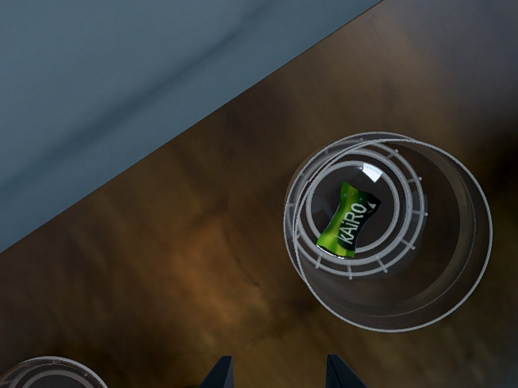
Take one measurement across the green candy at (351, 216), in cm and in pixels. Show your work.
Real span ≈ 4.3 cm
Opposite edges: (335, 252), (363, 191)
Span in the image = √((363 − 335)² + (252 − 191)²) = 67 px
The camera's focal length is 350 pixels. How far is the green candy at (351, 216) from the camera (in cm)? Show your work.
Depth = focal length × real span ÷ span in the image = 350 × 4.3 ÷ 67 = 22.5 cm
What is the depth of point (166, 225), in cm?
23.2
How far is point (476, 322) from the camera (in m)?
0.24
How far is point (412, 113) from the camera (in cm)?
22.3
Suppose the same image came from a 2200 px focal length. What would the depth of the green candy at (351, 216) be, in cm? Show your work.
Depth = focal length × real span ÷ span in the image = 2200 × 4.3 ÷ 67 = 141.2 cm
